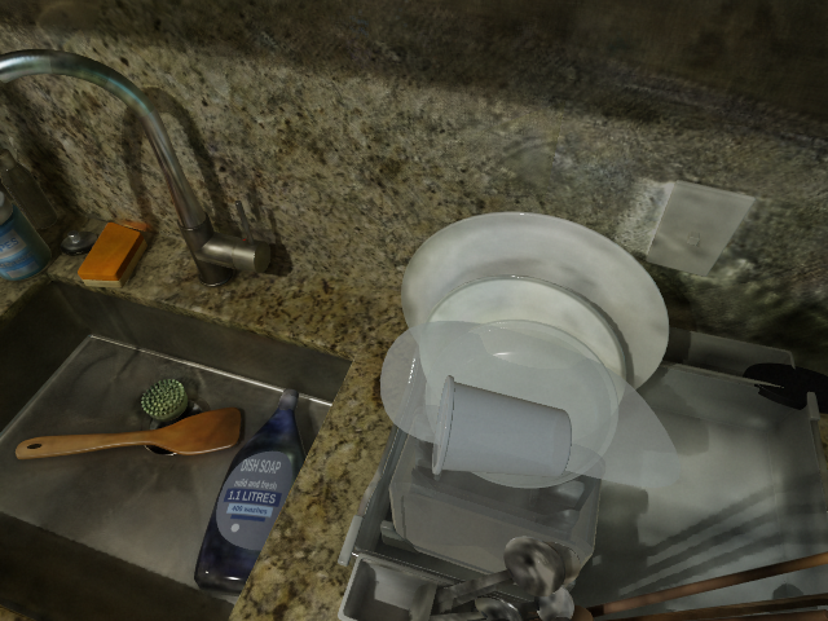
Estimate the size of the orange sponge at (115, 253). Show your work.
True span ≈ 10.6 cm
Edges: (95, 287), (130, 229)
Span in pixels = √((130 - 95)² + (287 - 229)²) = 68 px
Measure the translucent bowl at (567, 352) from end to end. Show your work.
True span ≈ 10.6 cm
Edges: (480, 335), (596, 354)
Span in pixels = √((596 - 480)² + (354 - 335)²) = 118 px
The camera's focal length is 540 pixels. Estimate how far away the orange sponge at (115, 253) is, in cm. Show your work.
Distance = focal length · true span / span in pixels = 540 · 10.6 / 68 = 84.2 cm
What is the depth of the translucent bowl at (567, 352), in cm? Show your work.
Distance = focal length · true span / span in pixels = 540 · 10.6 / 118 = 48.5 cm
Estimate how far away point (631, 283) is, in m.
0.47
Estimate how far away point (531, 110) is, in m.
0.53
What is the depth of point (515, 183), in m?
0.60
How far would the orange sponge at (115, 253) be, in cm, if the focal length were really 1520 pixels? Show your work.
Distance = focal length · true span / span in pixels = 1520 · 10.6 / 68 = 236.9 cm
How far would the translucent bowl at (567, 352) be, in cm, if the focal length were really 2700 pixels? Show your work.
Distance = focal length · true span / span in pixels = 2700 · 10.6 / 118 = 242.5 cm
